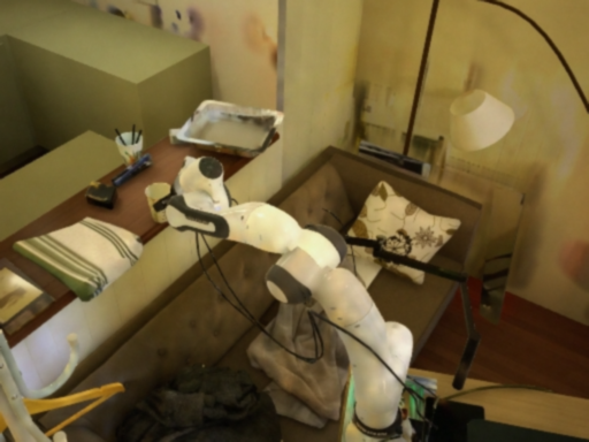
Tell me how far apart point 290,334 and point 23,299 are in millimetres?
987

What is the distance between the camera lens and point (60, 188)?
7.525 feet

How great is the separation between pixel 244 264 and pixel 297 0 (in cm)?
105.2

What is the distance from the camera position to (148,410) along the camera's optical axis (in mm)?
1804

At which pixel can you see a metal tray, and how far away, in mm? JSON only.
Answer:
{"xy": [226, 127], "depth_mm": 2392}

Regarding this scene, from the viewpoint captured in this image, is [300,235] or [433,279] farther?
[433,279]

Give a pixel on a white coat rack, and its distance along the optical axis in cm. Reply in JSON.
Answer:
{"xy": [16, 421], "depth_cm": 100.8}

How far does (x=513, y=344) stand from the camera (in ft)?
9.574

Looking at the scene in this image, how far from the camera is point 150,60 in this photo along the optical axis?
3.240 metres

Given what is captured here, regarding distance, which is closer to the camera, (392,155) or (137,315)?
(137,315)

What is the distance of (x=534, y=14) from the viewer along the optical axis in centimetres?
236.4

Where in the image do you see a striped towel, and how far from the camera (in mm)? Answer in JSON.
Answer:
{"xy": [108, 250], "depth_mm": 1797}

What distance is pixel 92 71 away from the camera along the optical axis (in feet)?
10.423

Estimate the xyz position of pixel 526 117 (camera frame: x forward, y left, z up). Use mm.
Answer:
(2614, -1041, 462)

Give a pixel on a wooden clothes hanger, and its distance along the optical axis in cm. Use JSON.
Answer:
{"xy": [107, 391], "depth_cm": 129.1}

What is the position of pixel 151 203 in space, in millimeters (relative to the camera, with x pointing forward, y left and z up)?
(1865, 459, 57)

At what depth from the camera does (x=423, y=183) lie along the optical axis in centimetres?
276.5

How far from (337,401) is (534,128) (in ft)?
4.924

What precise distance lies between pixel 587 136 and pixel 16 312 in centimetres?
230.6

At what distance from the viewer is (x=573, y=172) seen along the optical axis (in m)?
2.629

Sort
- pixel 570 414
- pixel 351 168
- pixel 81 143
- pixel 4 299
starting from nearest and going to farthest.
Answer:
pixel 4 299 → pixel 570 414 → pixel 81 143 → pixel 351 168
